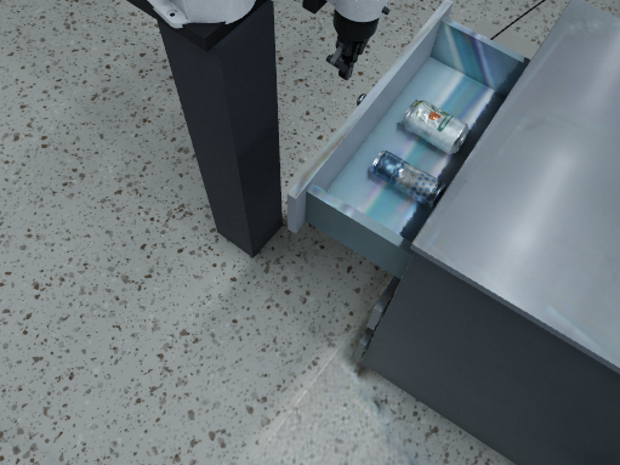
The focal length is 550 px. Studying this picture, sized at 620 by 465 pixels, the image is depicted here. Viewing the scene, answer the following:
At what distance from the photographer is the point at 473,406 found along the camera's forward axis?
3.836ft

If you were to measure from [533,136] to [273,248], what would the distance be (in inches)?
38.24

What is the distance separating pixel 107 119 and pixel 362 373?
1.17m

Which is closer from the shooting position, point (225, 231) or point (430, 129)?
point (430, 129)

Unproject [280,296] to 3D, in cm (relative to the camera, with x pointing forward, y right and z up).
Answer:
(159.6, -8.4, -18.7)

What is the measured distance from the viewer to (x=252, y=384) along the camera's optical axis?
148.6cm

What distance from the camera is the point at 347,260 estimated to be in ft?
5.42

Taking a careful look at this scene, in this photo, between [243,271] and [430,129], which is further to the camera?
[243,271]

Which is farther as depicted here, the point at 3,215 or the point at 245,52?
the point at 3,215

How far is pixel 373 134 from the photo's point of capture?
1093 millimetres

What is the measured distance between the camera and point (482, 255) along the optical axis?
735 mm

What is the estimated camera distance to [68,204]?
1.71 meters

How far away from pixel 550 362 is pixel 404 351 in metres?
0.39

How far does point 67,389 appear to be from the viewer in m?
1.47

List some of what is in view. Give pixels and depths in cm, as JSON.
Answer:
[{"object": "white drink can", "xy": [433, 123], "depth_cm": 103.2}]

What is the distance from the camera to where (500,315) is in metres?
0.78

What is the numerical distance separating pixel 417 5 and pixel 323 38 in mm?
420

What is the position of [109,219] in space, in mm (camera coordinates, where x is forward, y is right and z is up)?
(1691, -605, 40)
